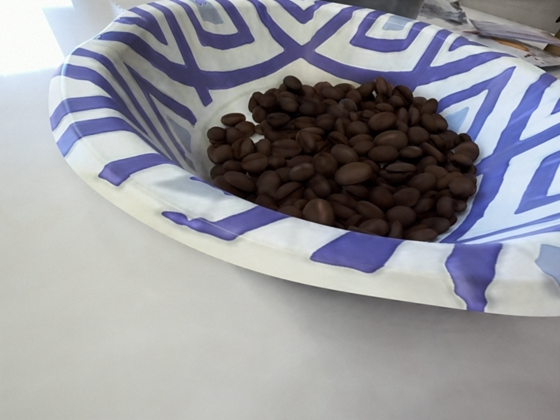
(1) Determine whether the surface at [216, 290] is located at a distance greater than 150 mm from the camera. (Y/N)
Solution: N
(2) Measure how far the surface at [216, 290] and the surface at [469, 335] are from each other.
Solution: Around 65 mm.
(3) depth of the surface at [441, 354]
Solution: The depth is 62 mm.
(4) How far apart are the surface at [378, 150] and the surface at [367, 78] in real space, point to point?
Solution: roughly 61 mm
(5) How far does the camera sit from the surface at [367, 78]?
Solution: I'd say 130 mm.
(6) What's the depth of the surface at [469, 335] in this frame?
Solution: 66 mm or so.
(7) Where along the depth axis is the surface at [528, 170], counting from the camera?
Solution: It's 75 mm away.
